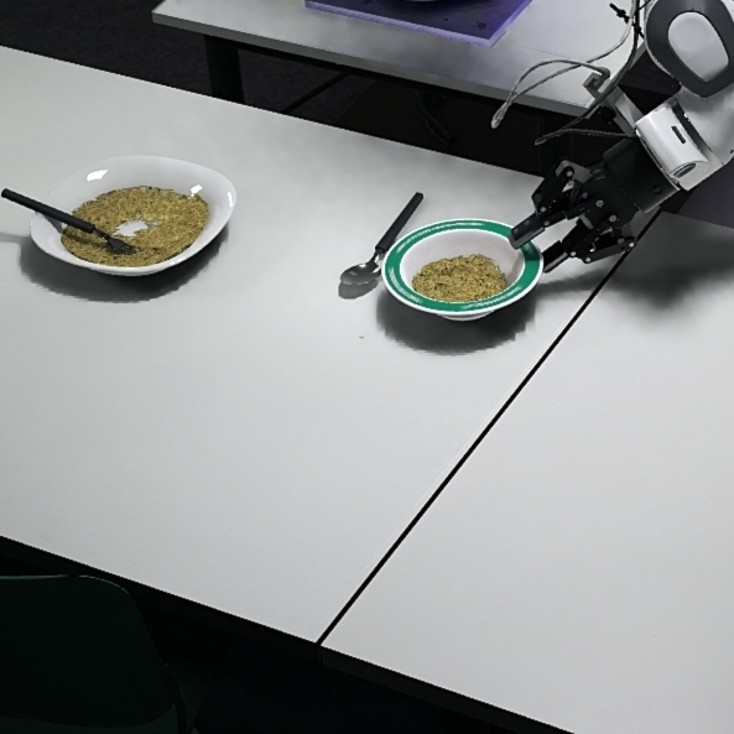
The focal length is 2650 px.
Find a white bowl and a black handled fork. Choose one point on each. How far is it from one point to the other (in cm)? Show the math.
White bowl: pixel (406, 261), depth ≈ 276.4 cm
Black handled fork: pixel (56, 214), depth ≈ 288.1 cm
Offset across the image ≈ 38.5 cm
Depth offset = 288.1 - 276.4 = 11.7 cm
Total distance = sqrt(offset across the image^2 + depth offset^2) = sqrt(38.5^2 + 11.7^2) = 40.2 cm
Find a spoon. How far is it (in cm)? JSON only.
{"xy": [359, 274], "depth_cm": 282.2}
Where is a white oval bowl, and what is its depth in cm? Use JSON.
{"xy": [218, 186], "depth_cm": 291.1}
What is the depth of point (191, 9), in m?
3.252
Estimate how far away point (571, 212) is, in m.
2.710
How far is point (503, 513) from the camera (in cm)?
250.5
